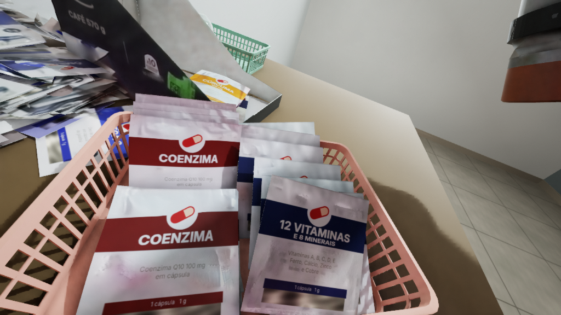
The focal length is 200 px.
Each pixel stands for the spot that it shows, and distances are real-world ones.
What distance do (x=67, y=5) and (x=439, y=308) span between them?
0.496 meters

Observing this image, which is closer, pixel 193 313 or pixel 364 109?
pixel 193 313

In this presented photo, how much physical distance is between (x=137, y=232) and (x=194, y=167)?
63 millimetres

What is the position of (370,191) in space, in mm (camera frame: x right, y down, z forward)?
(84, 32, 189)

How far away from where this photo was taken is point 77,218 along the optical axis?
15.0 centimetres

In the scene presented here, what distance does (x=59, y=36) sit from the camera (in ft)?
0.935

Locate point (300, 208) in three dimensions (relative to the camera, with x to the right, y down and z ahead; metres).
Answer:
(0.015, 0.038, 0.151)

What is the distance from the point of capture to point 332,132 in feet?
1.185

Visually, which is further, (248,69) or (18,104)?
(248,69)

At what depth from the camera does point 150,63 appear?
0.226 m

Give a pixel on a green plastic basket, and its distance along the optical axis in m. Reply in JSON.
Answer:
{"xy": [245, 63], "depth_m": 0.497}

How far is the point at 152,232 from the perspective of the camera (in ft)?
0.450

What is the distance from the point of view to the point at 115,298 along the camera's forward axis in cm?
11.5

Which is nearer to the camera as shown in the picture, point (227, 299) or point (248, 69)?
point (227, 299)

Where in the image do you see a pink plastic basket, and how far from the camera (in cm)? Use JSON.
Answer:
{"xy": [65, 281], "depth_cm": 12.1}

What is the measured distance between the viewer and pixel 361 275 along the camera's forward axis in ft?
0.526

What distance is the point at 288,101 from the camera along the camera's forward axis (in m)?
0.408

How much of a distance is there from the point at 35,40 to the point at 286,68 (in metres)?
0.463

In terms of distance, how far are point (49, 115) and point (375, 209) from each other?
33.4 centimetres
